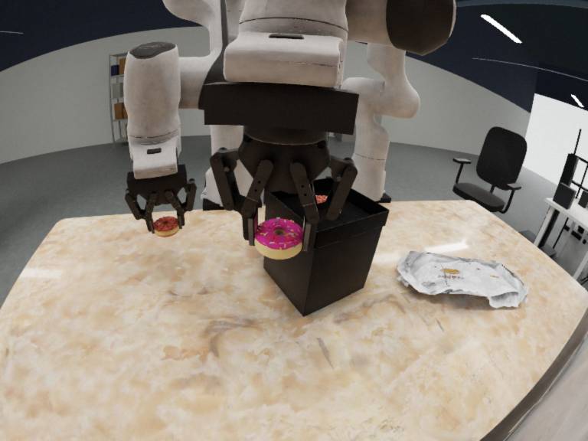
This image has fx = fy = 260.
Input: Need depth of the white bag located at column 426, row 273 from the camera.
A: 506 mm
B: 961 mm
Output: A: 506 mm
Input: Need depth of the pink mini donut located at column 279, row 243 from the camera.
A: 262 mm
B: 501 mm
Output: A: 262 mm
Input: Need depth of the orange mini donut located at column 166, row 223 from the camera.
A: 488 mm
B: 257 mm
C: 136 mm
D: 924 mm
Output: A: 488 mm
Input: Need depth of the black box located at column 311, row 289 from the camera.
A: 393 mm
B: 266 mm
C: 581 mm
Output: A: 393 mm
Input: Need depth of the spot at pixel column 362, row 314 from the camera.
A: 110 mm
B: 435 mm
C: 56 mm
D: 219 mm
Output: B: 435 mm
Input: Need depth of the spot at pixel column 302, row 22 from the camera.
A: 81 mm
B: 48 mm
C: 138 mm
D: 28 mm
Output: C: 138 mm
Input: From the camera's point of view, which is nearer: the spot at pixel column 345, row 43 or the spot at pixel column 543, row 271?
A: the spot at pixel column 543, row 271
B: the spot at pixel column 345, row 43
Output: B: the spot at pixel column 345, row 43
